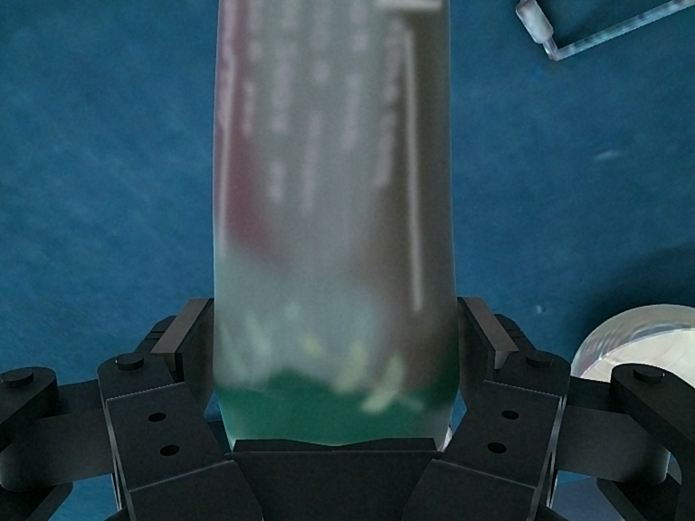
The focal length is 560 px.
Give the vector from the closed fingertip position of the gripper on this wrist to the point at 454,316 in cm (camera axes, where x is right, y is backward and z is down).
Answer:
(2.9, 1.7, -0.6)

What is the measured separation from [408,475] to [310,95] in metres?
0.080

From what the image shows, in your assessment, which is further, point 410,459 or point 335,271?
point 335,271

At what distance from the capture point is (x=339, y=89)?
0.121 meters

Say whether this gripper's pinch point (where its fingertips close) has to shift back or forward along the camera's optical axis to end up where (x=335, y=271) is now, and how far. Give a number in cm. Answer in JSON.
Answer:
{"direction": "back", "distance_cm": 3.6}

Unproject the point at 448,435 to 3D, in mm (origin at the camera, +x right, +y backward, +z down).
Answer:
(79, -439, 137)

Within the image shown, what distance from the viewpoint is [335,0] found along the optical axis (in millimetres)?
123

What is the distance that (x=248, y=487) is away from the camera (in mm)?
63

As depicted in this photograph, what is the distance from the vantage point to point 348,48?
0.400 feet

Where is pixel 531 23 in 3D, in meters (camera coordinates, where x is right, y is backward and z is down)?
(0.091, -0.278, -0.117)

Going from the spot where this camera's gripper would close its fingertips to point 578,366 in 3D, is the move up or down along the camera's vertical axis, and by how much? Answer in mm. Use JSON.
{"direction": "down", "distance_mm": 51}

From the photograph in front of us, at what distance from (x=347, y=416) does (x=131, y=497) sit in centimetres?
6.0

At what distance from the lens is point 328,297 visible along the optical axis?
11.7 centimetres

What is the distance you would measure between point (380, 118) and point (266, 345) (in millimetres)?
55

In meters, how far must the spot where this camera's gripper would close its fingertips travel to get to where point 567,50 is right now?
0.213

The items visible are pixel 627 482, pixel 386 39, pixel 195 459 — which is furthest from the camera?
pixel 386 39

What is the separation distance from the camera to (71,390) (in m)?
0.109

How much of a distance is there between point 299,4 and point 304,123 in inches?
1.06

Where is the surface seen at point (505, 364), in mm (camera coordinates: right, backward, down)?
(30, -108, 20)

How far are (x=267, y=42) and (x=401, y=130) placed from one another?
36 mm

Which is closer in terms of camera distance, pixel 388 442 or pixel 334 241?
pixel 388 442

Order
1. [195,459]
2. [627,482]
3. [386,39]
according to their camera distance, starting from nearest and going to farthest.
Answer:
[195,459], [627,482], [386,39]

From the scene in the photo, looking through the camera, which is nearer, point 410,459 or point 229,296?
point 410,459

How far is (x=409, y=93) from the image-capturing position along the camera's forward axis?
0.414 ft

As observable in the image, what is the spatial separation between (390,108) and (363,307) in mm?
44

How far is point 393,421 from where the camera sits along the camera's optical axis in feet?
0.389

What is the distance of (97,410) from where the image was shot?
0.102 m
